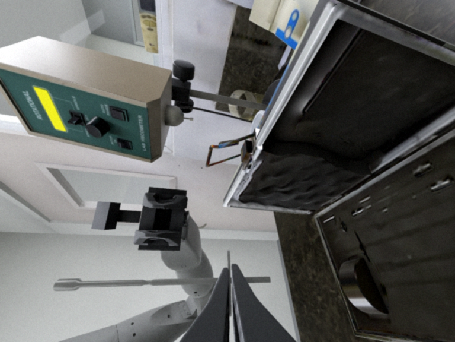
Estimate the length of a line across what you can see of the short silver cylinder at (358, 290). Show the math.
Actual size ≈ 3.0 cm
Edge pixels: (347, 296), (375, 283)
Size in pixels = √((375 - 347)² + (296 - 283)²) = 31 px
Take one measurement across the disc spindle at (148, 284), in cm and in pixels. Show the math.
Actual size ≈ 9.3 cm
Edge pixels: (54, 284), (212, 284)
Size in pixels = 212 - 54 = 158 px
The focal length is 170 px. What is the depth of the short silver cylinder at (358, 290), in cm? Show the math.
Depth = focal length · actual size / size in pixels = 170 · 3.0 / 31 = 16.5 cm
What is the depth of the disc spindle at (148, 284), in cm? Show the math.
Depth = focal length · actual size / size in pixels = 170 · 9.3 / 158 = 10.0 cm
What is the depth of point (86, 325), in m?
1.319
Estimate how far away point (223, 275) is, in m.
0.088
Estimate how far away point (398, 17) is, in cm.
21.1
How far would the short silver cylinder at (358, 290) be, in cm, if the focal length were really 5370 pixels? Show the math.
Depth = focal length · actual size / size in pixels = 5370 · 3.0 / 31 = 519.7 cm
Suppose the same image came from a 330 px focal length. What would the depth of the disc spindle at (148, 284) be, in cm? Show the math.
Depth = focal length · actual size / size in pixels = 330 · 9.3 / 158 = 19.4 cm
